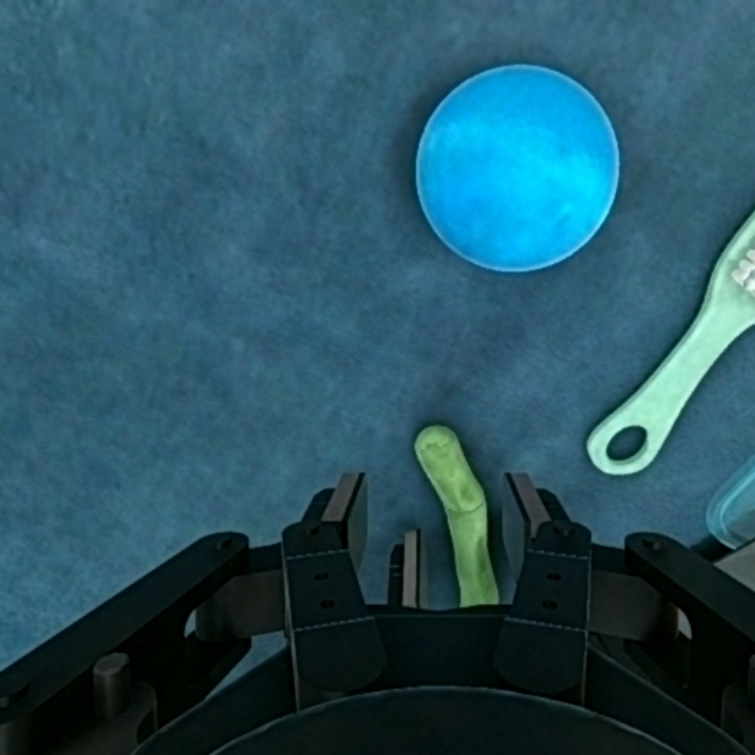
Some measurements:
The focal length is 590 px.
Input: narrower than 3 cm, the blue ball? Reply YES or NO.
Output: NO
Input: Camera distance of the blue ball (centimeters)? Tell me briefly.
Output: Estimated at 15.7 cm.
